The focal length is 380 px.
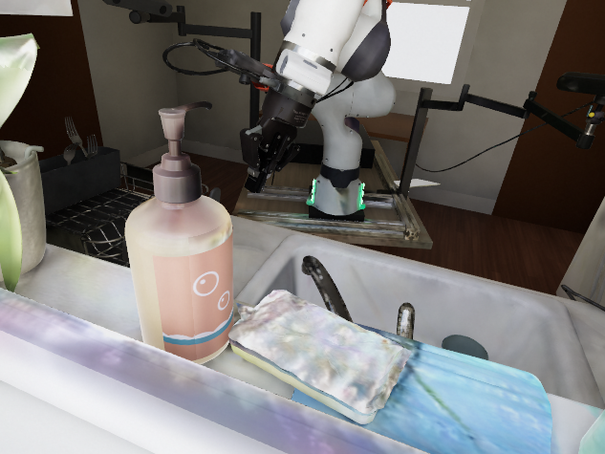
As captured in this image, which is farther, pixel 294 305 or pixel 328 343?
pixel 294 305

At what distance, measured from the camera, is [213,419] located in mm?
184

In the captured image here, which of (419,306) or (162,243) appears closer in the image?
(162,243)

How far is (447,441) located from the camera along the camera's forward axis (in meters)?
0.235

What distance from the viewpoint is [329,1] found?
1.659 feet

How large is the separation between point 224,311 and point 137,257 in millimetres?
70

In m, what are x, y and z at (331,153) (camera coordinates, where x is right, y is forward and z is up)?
(0.082, 1.087, 0.209)

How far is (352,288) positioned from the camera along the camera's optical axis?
920 millimetres

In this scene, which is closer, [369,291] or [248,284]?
[248,284]

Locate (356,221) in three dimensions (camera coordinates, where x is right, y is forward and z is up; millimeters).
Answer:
(164, 1172, 17)

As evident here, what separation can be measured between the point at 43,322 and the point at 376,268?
728 mm

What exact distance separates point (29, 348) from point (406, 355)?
0.764 ft

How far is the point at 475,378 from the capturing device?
279 mm

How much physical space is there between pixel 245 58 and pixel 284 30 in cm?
10.0

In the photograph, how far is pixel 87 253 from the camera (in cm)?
69.5

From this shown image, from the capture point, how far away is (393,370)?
0.818ft

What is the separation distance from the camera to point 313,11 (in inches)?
20.20
